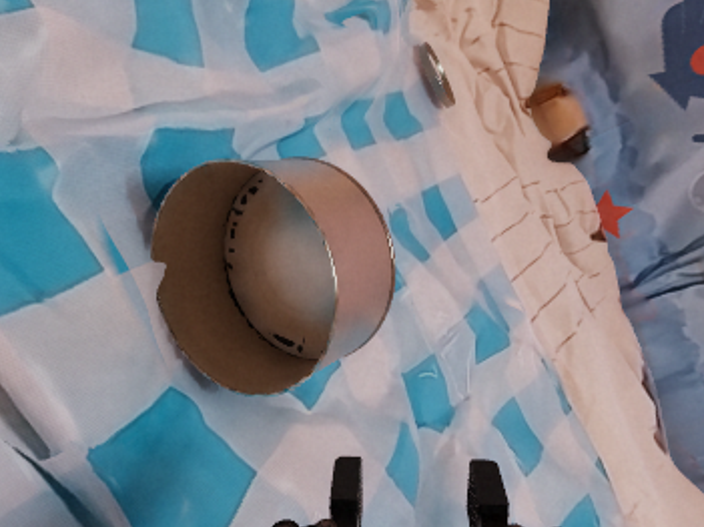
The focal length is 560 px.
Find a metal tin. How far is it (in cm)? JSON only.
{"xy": [269, 237], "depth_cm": 27.7}
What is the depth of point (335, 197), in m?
0.23
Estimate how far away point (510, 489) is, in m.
0.47
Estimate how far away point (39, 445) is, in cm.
18.9
